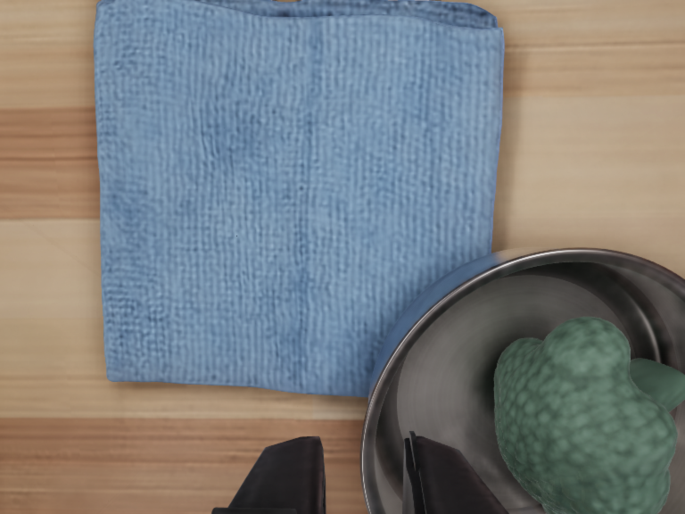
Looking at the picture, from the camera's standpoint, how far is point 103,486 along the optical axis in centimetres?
22.0

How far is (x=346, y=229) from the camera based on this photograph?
0.629 ft

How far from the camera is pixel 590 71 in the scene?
189 mm

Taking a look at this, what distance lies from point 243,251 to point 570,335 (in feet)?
0.283

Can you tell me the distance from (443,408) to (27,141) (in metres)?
0.136

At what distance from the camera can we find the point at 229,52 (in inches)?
7.24

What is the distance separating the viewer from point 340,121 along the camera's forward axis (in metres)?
0.186

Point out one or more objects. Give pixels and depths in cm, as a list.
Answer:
- green toy broccoli [603,409]: 15.6 cm

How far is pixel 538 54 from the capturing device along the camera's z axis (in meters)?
0.189

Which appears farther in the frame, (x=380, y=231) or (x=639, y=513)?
(x=380, y=231)

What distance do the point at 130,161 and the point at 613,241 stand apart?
13.2 centimetres

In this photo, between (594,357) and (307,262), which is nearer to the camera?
(594,357)

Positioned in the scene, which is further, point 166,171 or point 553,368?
point 166,171

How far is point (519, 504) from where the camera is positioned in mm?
207

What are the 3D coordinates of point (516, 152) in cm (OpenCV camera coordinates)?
(4.7, -2.8, 19.4)

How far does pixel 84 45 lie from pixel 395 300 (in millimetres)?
108

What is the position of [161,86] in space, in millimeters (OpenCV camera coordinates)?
(-47, -44, 187)

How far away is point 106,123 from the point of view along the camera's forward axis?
7.47 inches
